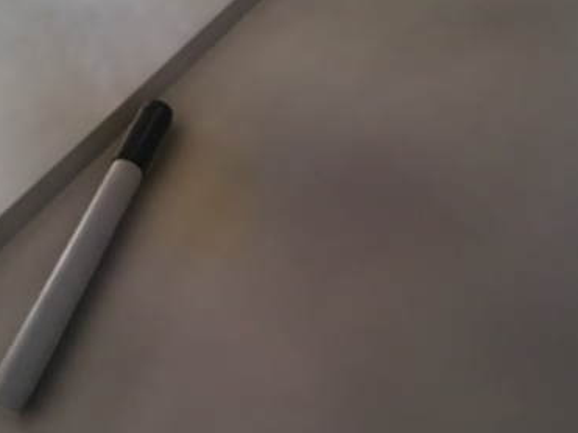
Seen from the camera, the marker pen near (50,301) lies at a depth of 0.192 meters.
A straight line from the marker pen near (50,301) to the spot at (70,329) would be 0.014 meters long.
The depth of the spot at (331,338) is 0.177 meters.
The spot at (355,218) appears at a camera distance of 0.204 meters.
